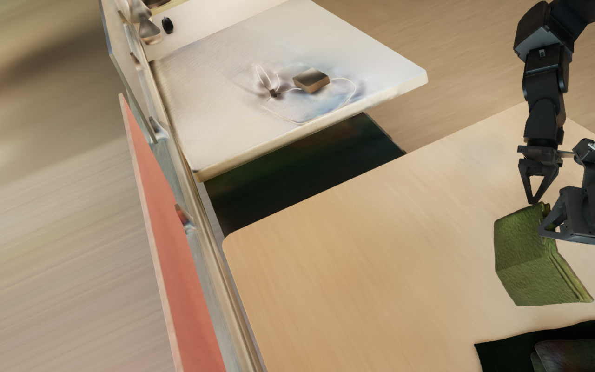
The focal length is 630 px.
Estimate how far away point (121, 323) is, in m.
2.544
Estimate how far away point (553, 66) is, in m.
1.249
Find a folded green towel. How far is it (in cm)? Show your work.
Position in the image: (518, 262)
Edge pixels: (511, 213), (553, 304)
Apparent span = sqrt((553 - 511)^2 + (304 - 213)^2) = 100 px
True span ≈ 15.3 cm
Distance from the camera = focal length * true span / apparent span = 630 * 15.3 / 100 = 96.4 cm
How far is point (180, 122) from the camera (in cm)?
210.7
